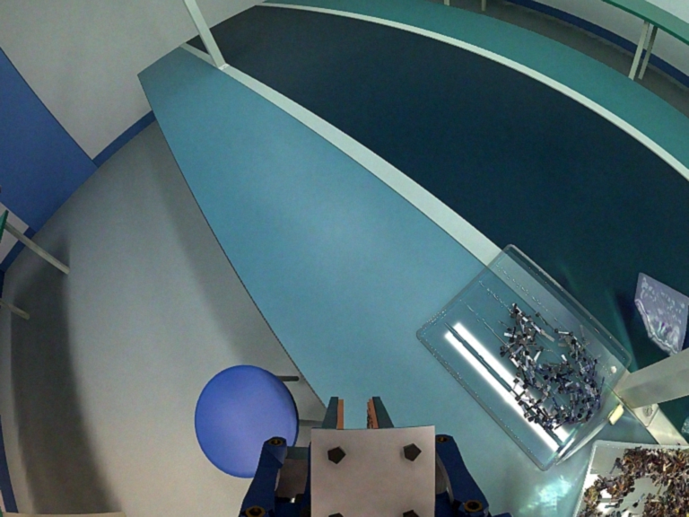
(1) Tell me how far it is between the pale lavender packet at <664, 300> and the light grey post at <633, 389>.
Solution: 0.219 metres
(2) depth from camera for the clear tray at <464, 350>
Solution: 0.470 metres
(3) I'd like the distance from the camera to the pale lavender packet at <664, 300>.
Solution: 0.397 metres
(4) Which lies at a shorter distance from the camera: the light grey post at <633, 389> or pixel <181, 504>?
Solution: the light grey post at <633, 389>
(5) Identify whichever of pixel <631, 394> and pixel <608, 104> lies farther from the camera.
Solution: pixel <608, 104>
